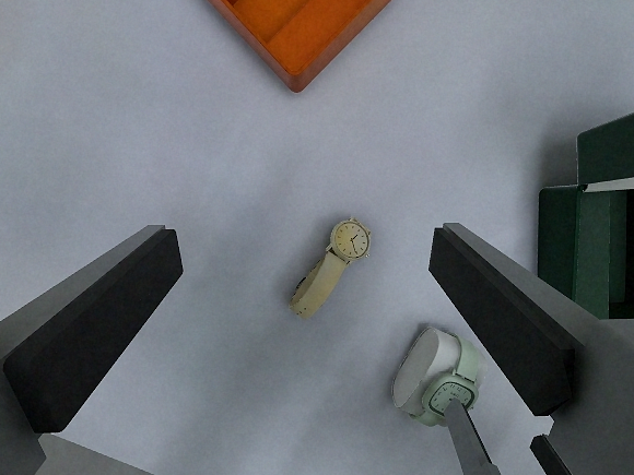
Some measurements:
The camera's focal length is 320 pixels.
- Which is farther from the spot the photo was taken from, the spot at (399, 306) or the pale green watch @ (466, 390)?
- the spot at (399, 306)
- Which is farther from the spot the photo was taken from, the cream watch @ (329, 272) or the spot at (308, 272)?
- the spot at (308, 272)
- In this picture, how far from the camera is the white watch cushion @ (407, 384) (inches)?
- about 10.0 inches
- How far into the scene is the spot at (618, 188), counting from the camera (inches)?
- about 8.7 inches
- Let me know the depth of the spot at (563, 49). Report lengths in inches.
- about 9.9 inches
